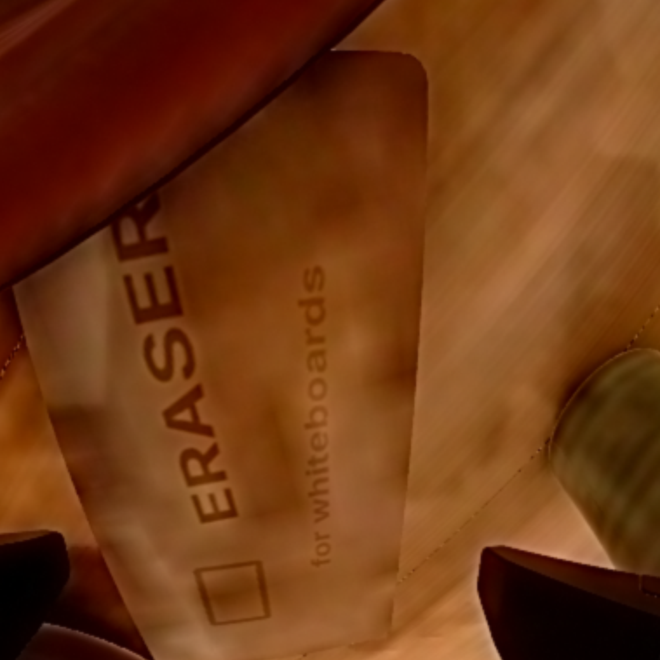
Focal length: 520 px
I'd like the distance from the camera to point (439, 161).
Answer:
Around 4.4 inches.
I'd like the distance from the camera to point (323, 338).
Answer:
Around 2.9 inches.
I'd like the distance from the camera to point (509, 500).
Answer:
Around 6.8 inches.
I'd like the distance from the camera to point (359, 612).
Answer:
Around 4.3 inches.
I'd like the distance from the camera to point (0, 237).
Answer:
Around 1.2 inches.
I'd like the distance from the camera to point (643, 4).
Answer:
Around 4.1 inches.
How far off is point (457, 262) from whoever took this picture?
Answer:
Point (457, 262) sits about 4.9 inches away.
